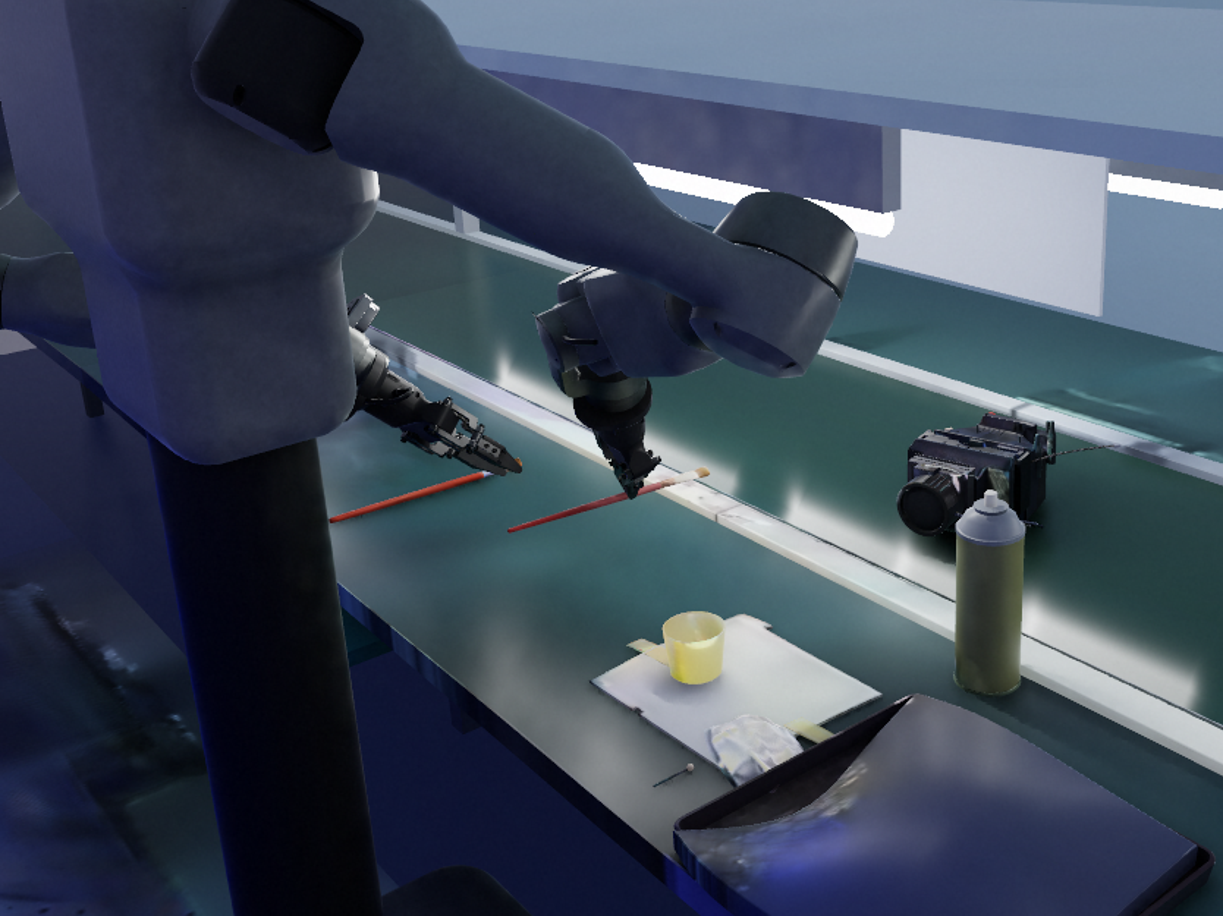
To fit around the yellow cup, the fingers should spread 0.06 meters.
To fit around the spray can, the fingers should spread 0.06 meters.
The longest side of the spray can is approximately 0.20 meters.
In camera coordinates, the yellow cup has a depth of 1.34 meters.
